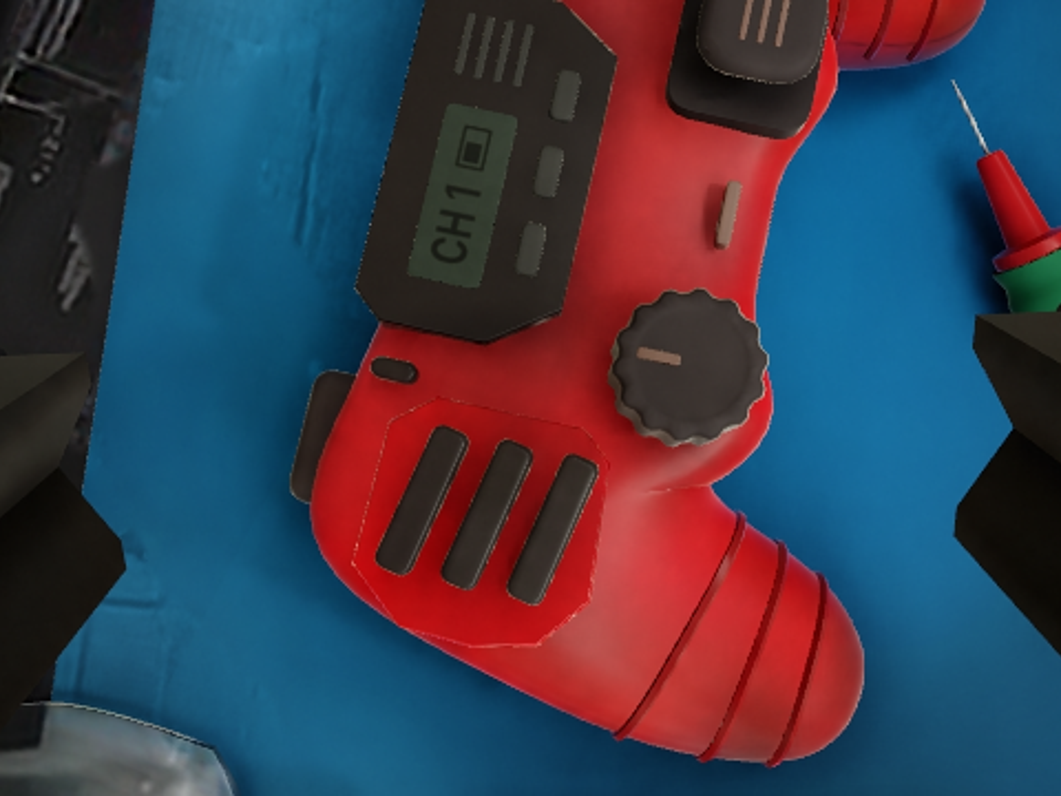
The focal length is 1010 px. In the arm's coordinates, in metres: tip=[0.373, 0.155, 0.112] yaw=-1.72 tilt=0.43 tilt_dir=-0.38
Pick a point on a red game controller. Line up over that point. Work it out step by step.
Red game controller: at (513, 357)
Going straight down, the gripper lands at: (507, 421)
Gap right in the image ≈ 0.002 m
Gap up in the image ≈ 0.009 m
Image right, in the arm's axes = (cos(yaw), sin(yaw)) = (cos(-1.72), sin(-1.72)) = (-0.149, -0.989)
Image up, in the arm's axes = (-sin(yaw), cos(yaw)) = (0.989, -0.149)
Move = gap right × image right + gap up × image up = 0.002 × (-0.149, -0.989) + 0.009 × (0.989, -0.149) = (0.009, -0.003) m
Goal = tip + move = (0.373, 0.155) + (0.009, -0.003) = (0.382, 0.152) m
Length of the move = √(0.009² + (-0.003)²) = 0.009 m
Already lined up (within 0.02 m)? 0.009 < 0.02, so yes
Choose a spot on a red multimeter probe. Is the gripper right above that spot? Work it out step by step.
Red multimeter probe: at (1048, 255)
Going straight down, the gripper lands at: (507, 421)
Gap right in the image ≈ 0.104 m
Gap up in the image ≈ 0.030 m
Image right, in the arm's axes = (cos(yaw), sin(yaw)) = (cos(-1.72), sin(-1.72)) = (-0.149, -0.989)
Image up, in the arm's axes = (-sin(yaw), cos(yaw)) = (0.989, -0.149)
Move = gap right × image right + gap up × image up = 0.104 × (-0.149, -0.989) + 0.030 × (0.989, -0.149) = (0.014, -0.107) m
Goal = tip + move = (0.373, 0.155) + (0.014, -0.107) = (0.387, 0.048) m
Length of the move = √(0.014² + (-0.107)²) = 0.108 m
Lined up (within 0.02 m)? 0.108 ≥ 0.02, so no
